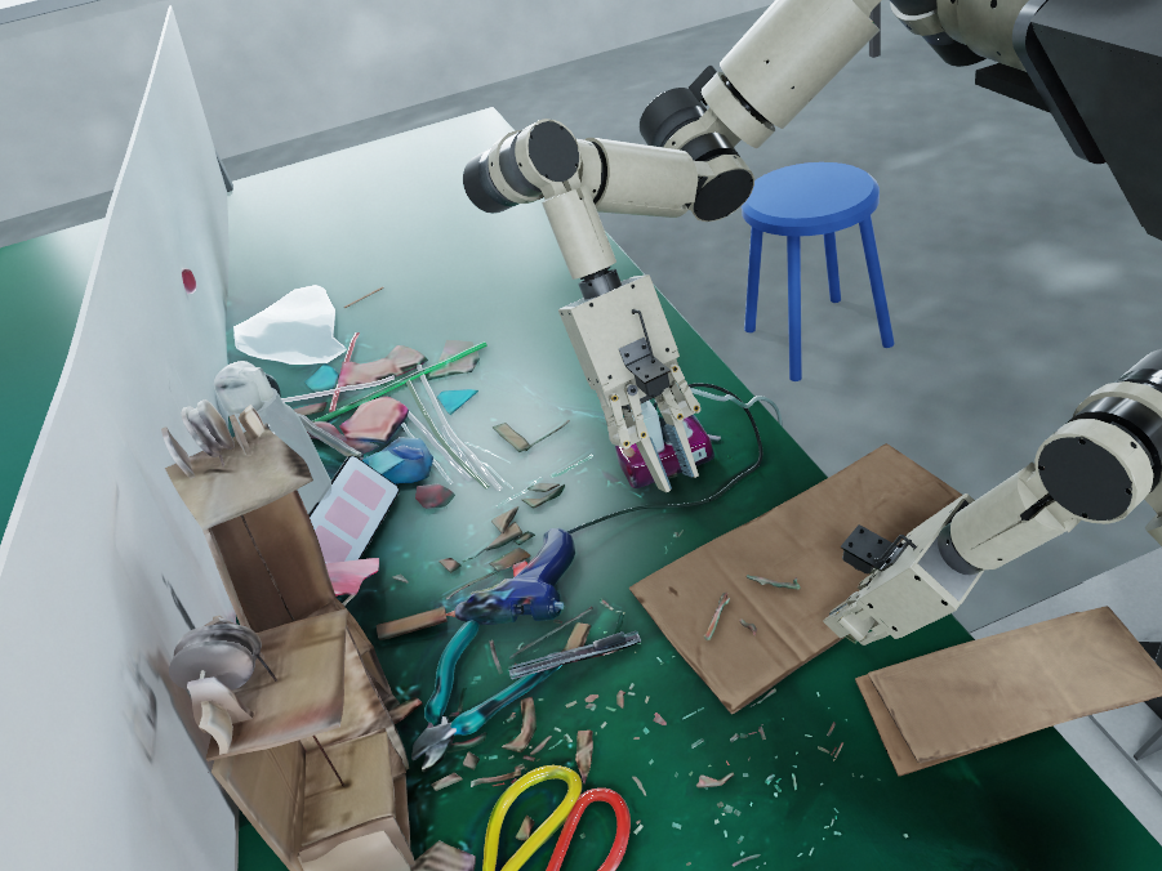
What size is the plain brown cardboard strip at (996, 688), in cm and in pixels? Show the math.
True span ≈ 22.6 cm
Edges: (892, 718), (1142, 647)
Apparent span = √((1142 − 892)² + (718 − 647)²) = 260 px
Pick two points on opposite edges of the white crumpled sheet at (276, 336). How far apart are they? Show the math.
True span ≈ 16.3 cm
Edges: (237, 348), (333, 319)
Apparent span = √((333 − 237)² + (348 − 319)²) = 100 px
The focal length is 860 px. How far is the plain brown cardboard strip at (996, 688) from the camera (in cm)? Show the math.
Depth = focal length × true span ÷ apparent span = 860 × 22.6 ÷ 260 = 74.8 cm
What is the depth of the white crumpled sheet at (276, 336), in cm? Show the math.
Depth = focal length × true span ÷ apparent span = 860 × 16.3 ÷ 100 = 140.2 cm
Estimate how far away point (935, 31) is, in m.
0.87
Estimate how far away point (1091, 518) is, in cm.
48.6
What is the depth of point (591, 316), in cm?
76.4
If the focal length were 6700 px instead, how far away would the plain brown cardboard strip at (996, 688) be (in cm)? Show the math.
Depth = focal length × true span ÷ apparent span = 6700 × 22.6 ÷ 260 = 582.4 cm
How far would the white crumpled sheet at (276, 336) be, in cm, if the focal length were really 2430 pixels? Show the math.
Depth = focal length × true span ÷ apparent span = 2430 × 16.3 ÷ 100 = 396.1 cm
